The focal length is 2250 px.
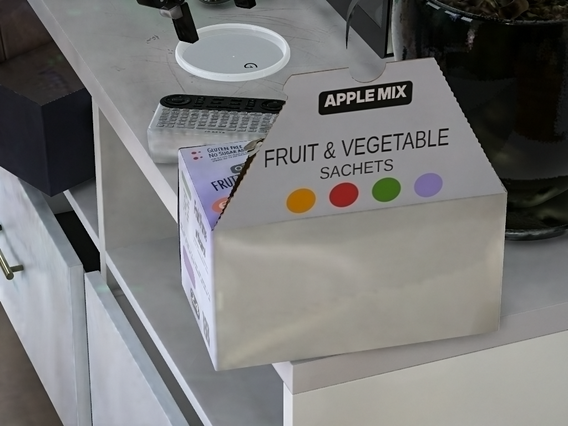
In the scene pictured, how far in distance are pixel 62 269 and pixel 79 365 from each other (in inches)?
4.56

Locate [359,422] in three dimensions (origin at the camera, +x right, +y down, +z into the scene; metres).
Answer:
(0.064, 0.179, 1.924)

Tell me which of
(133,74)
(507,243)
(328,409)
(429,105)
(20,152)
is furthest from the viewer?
(20,152)

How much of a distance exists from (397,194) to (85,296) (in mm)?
726

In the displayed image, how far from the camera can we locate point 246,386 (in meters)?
2.192

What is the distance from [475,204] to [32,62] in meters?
1.049

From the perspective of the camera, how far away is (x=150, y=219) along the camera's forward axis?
2.403 meters

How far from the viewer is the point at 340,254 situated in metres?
1.821

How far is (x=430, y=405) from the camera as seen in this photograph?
1945 millimetres

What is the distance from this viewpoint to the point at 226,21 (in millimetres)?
2403

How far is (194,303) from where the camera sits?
191.4cm

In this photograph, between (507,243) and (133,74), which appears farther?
(133,74)

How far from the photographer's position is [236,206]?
177.5cm

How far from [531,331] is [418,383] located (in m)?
0.110

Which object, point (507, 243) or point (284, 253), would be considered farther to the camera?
point (507, 243)

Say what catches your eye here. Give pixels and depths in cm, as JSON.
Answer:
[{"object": "white round tub lid", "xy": [250, 61], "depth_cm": 232.3}]

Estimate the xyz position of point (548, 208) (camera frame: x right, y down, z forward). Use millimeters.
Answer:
(243, -4, 2069)

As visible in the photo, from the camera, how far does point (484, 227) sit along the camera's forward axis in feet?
6.051
